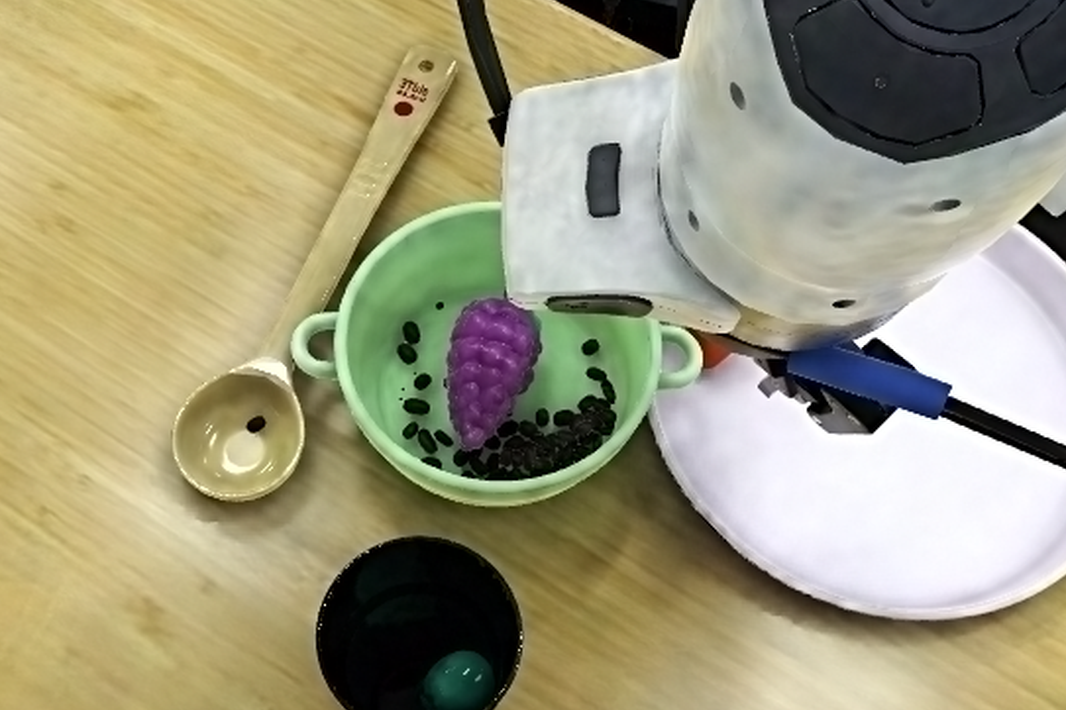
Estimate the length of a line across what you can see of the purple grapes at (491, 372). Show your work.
Actual size ≈ 4.3 cm
Edge pixels: (446, 359), (531, 384)
Size in the image = sqrt((531 - 446)^2 + (384 - 359)^2) = 89 px
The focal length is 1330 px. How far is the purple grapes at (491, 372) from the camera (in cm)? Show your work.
Depth = focal length * actual size / size in the image = 1330 * 4.3 / 89 = 64.3 cm
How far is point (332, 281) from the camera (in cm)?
67.9
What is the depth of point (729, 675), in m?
0.623
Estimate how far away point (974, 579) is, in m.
0.643
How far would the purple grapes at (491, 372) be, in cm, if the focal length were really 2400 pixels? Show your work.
Depth = focal length * actual size / size in the image = 2400 * 4.3 / 89 = 116.0 cm
